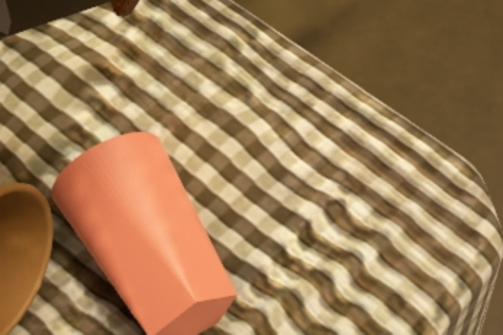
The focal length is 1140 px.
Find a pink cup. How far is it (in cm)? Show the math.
Location: (119, 187)
Edge pixels: (98, 263), (196, 214)
Apparent size = √((196 − 98)² + (263 − 214)²) = 110 px
Physical size ≈ 5.6 cm
Distance from the camera = focal length × physical size ÷ apparent size = 1140 × 5.6 ÷ 110 = 58.0 cm
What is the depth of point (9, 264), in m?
0.61
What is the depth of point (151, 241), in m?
0.57
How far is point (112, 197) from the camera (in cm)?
57.9
